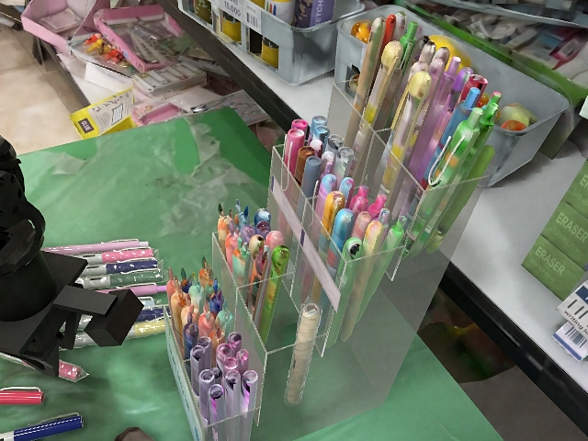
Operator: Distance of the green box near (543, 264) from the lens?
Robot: Looks like 49.3 centimeters.
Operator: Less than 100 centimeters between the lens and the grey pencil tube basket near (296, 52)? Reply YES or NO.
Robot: YES.
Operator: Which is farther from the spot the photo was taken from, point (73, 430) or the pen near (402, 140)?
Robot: Point (73, 430) lies farther out.
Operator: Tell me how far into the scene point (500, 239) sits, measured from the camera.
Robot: Around 53.6 centimeters.
